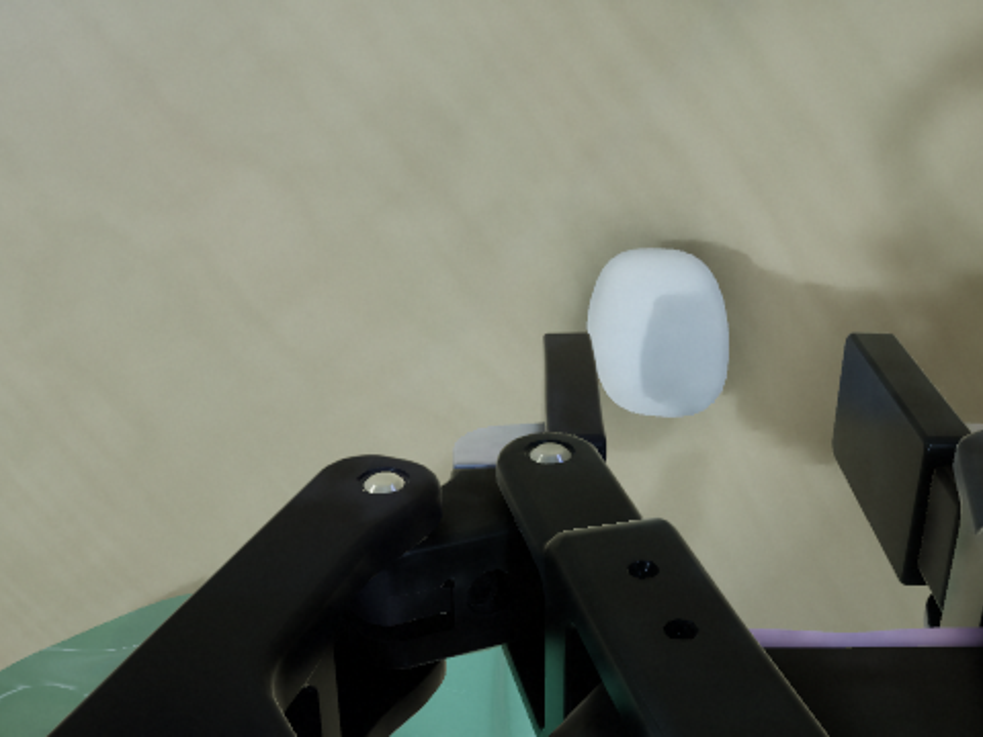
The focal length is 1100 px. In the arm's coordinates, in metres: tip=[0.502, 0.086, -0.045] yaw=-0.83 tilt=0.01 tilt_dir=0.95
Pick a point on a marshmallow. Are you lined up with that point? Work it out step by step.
Marshmallow: at (674, 312)
Where the gripper would land: (689, 324)
Error right in the image: about -0.003 m
Error up in the image: about 0.001 m
Image right, in the arm's axes = (cos(yaw), sin(yaw)) = (cos(-0.83), sin(-0.83)) = (0.675, -0.738)
Image up, in the arm's axes = (-sin(yaw), cos(yaw)) = (0.738, 0.675)
Move = error right * image right + error up * image up = -0.003 * (0.675, -0.738) + 0.001 * (0.738, 0.675) = (-0.001, 0.003) m
Goal = tip + move = (0.502, 0.086) + (-0.001, 0.003) = (0.501, 0.089) m
Length of the move = sqrt((-0.001)^2 + 0.003^2) = 0.003 m
Lined up (within 0.02 m)? 0.003 < 0.02, so yes
